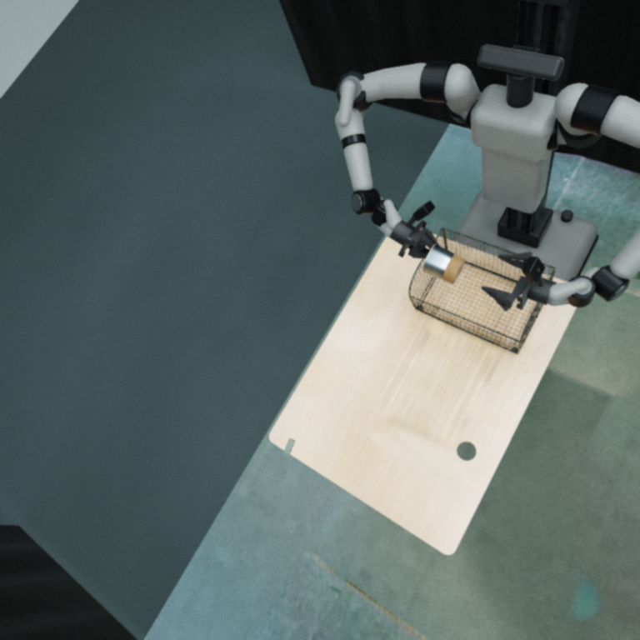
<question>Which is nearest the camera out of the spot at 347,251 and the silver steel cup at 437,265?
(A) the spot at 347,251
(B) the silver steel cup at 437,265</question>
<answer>B</answer>
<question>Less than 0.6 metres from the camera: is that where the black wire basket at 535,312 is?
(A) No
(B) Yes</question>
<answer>A</answer>
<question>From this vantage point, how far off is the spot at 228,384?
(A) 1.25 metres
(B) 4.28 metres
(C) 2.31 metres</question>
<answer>C</answer>
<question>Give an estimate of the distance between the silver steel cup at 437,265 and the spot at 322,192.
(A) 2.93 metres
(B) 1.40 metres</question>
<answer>B</answer>
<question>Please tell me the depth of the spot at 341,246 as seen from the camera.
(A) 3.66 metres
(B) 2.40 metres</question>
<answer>B</answer>
